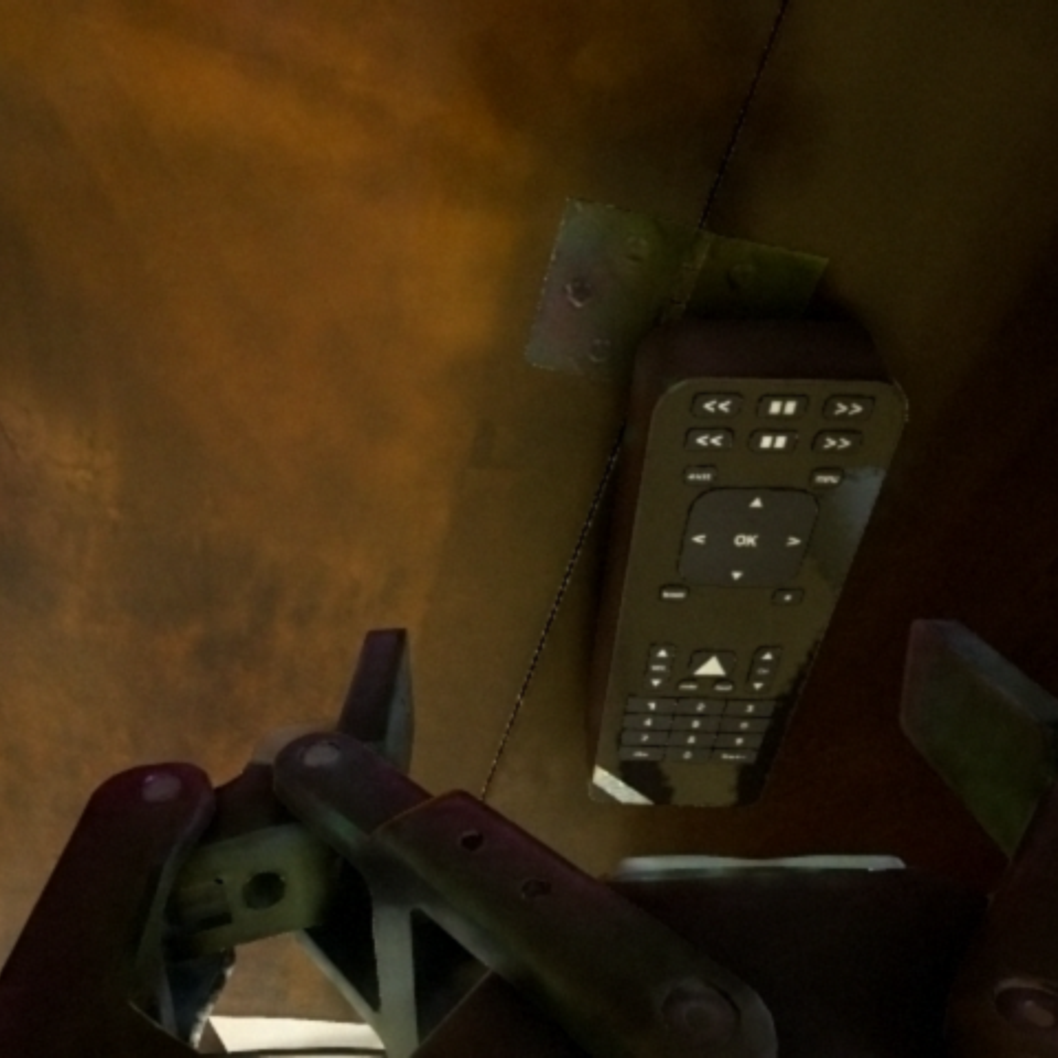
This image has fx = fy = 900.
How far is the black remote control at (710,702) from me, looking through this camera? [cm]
About 25.8 centimetres.

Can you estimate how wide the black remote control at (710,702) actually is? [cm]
About 6.0 centimetres.

